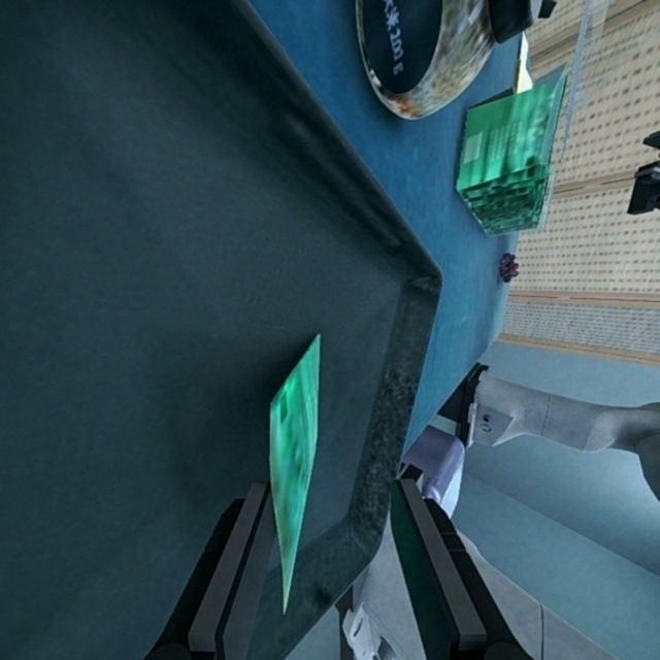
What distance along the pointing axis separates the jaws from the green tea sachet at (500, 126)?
22.2 centimetres
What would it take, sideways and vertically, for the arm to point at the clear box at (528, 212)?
Right: 28.4 centimetres; up: 18.7 centimetres
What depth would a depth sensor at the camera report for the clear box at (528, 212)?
31.3 centimetres
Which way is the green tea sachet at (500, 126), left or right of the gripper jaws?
Right
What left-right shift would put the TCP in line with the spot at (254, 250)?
Left: 3.9 centimetres
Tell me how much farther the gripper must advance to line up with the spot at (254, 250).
5.0 centimetres
